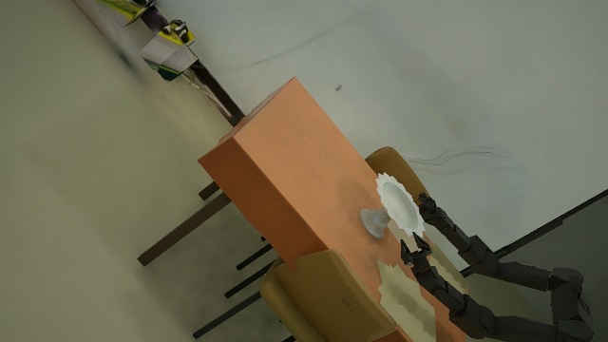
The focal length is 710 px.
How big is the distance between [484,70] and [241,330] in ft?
5.79

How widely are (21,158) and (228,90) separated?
150.8 centimetres

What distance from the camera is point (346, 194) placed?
293.5 cm

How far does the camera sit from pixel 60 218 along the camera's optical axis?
8.906 feet

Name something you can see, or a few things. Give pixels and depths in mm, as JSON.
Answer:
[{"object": "brown chair", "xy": [322, 301], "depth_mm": 2608}, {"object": "pedestal dish", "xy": [408, 220], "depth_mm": 2929}]

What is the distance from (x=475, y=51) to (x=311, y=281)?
1.64m

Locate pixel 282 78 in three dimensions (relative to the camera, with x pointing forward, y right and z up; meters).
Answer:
(3.910, -0.118, 0.511)

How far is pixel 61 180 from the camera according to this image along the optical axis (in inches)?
111.37

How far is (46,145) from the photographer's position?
112.98 inches

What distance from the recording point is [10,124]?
2.79 meters

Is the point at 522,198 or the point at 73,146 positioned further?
the point at 522,198

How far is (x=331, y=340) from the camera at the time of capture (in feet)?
9.03

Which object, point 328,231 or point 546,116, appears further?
point 546,116

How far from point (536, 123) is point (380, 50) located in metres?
0.88

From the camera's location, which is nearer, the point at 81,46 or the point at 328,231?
the point at 328,231

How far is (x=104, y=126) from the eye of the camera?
3.21m

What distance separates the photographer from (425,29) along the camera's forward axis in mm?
3603

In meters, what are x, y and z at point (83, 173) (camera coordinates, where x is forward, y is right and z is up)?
(2.944, -0.917, -0.010)
